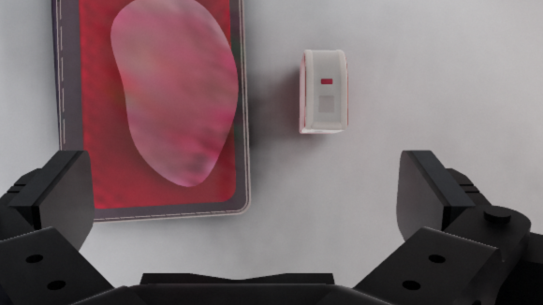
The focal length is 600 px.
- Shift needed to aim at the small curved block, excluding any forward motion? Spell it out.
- right by twenty-five millimetres, up by fifteen millimetres
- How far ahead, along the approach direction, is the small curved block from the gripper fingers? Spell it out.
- seventy millimetres
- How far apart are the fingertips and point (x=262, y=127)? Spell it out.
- one hundred twenty-three millimetres
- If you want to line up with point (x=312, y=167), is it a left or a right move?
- right
